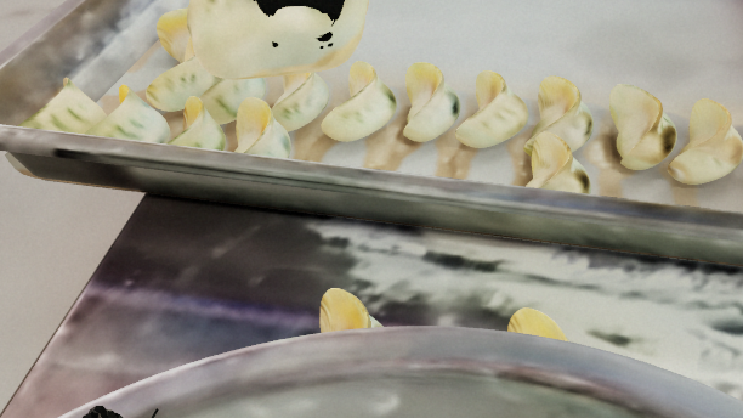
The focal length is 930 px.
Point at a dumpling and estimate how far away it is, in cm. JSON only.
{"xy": [232, 49], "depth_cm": 24.7}
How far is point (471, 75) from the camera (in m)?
0.545
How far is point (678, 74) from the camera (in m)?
0.545
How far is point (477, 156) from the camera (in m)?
0.476
